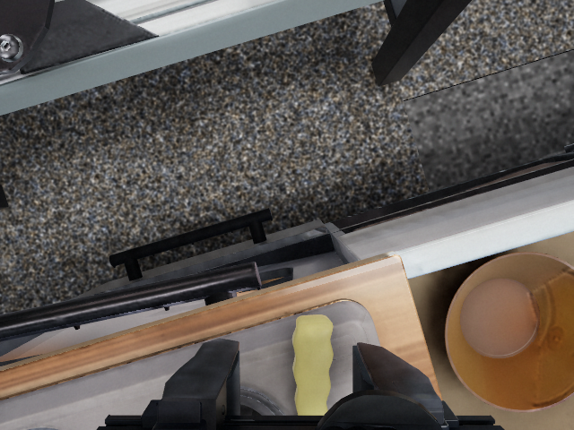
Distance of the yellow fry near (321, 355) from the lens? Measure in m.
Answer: approx. 0.190 m
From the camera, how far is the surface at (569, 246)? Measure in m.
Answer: approx. 0.304 m
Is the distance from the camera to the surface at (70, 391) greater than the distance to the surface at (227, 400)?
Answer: yes
